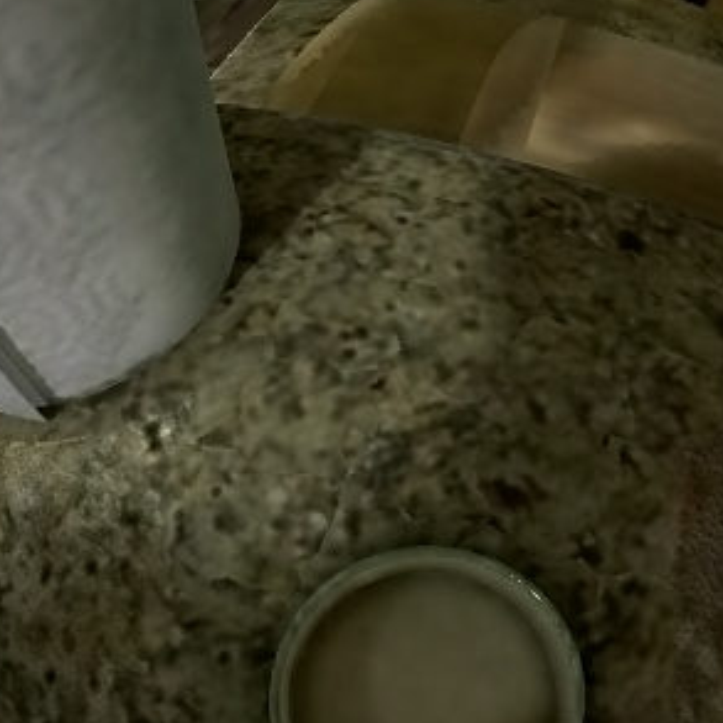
Question: what's the gap in depth from the spot at (275, 563) to the spot at (220, 398)
Answer in centimetres.
Answer: Looks like 2.5 centimeters.

Question: what's the gap in depth from the spot at (336, 655) to the spot at (161, 309)
Answer in centimetres.
Answer: Looks like 3.4 centimeters.

Question: what's the gap in depth from the spot at (299, 709) to the spot at (699, 408)
Answer in centimetres.
Answer: Looks like 4.1 centimeters.

Question: How far into the scene is the spot at (18, 578), counting from the camera? Answer in centimetres.
Answer: Its depth is about 16.1 centimeters.

Question: Measure the spot at (699, 408) to the spot at (299, 709), straight line. Answer in centimetres.
Answer: Somewhere around 14.8 centimeters.

